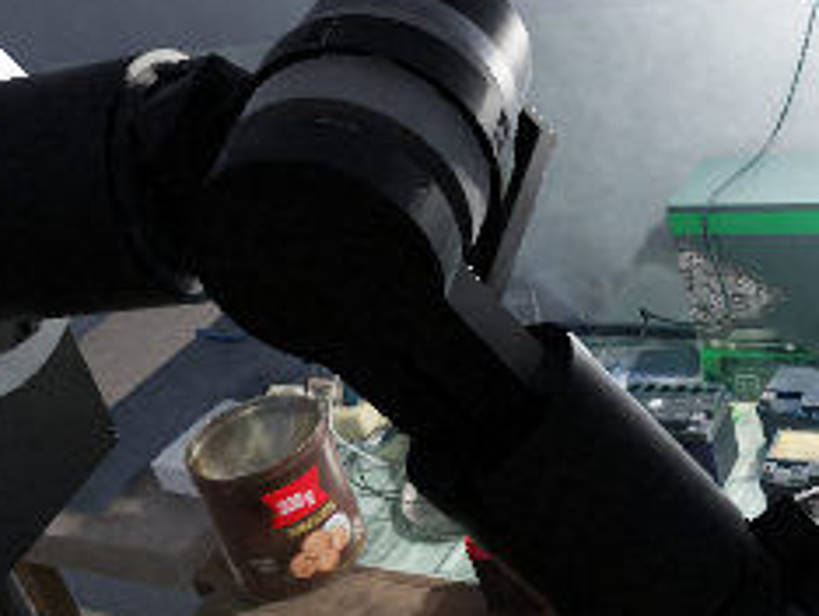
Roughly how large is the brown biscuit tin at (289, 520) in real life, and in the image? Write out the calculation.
Real size ≈ 22.8 cm
Endpoints: (238, 402), (320, 591)
Size in the image = sqrt((320 - 238)^2 + (591 - 402)^2) = 206 px
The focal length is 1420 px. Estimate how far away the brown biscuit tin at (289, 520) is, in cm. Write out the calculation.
Distance = focal length * real size / size in the image = 1420 * 22.8 / 206 = 157.2 cm
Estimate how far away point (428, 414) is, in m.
0.68
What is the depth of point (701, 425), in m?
1.43
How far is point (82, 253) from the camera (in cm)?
70.0
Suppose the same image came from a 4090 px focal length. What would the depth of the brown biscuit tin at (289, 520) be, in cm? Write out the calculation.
Distance = focal length * real size / size in the image = 4090 * 22.8 / 206 = 452.7 cm
